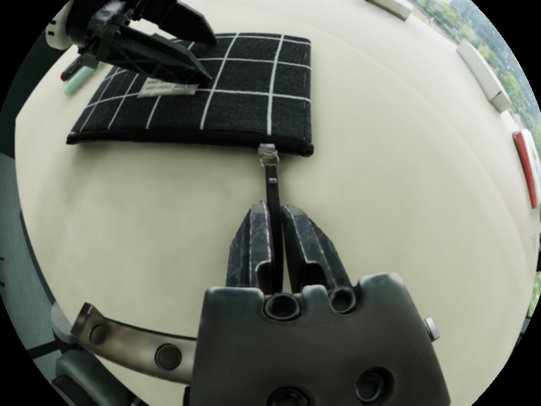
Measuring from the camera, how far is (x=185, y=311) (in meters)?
0.10

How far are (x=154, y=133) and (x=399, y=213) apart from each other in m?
0.17

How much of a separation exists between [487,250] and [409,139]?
16.0 centimetres

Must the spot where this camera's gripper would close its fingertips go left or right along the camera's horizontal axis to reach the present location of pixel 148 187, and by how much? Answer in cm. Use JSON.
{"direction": "left", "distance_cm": 8.3}

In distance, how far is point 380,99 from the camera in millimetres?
138

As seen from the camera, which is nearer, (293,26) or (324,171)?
(324,171)

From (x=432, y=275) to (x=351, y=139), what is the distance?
0.12 meters

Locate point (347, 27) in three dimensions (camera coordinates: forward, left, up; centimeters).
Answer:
(16.6, -9.8, 22.3)

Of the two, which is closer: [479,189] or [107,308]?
[107,308]

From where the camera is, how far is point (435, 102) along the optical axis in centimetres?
14.7

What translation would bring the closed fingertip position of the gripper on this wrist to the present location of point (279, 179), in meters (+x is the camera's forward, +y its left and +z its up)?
(0.009, -0.004, 0.019)

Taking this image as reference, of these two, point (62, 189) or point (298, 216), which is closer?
point (298, 216)

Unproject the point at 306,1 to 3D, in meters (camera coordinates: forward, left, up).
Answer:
(0.181, -0.054, 0.303)

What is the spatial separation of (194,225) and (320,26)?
25.1 cm

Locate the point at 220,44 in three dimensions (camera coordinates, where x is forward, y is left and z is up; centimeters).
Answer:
(12.6, 4.3, 13.5)

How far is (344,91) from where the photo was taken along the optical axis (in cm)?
13.7

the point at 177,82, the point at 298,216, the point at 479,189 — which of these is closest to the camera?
the point at 298,216

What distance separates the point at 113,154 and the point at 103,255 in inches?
3.09

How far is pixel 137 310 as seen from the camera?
9.6 cm

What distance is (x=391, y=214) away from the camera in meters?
0.12

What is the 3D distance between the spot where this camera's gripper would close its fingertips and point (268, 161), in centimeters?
3.3

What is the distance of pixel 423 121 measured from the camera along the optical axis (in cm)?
13.8

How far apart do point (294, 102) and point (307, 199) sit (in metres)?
0.06

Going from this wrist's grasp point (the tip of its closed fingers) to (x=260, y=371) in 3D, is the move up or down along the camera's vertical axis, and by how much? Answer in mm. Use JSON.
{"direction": "down", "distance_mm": 15}

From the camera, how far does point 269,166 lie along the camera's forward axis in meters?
0.11

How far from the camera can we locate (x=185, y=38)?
0.11m

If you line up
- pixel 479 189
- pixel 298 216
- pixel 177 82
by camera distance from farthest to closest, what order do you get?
pixel 479 189 → pixel 177 82 → pixel 298 216
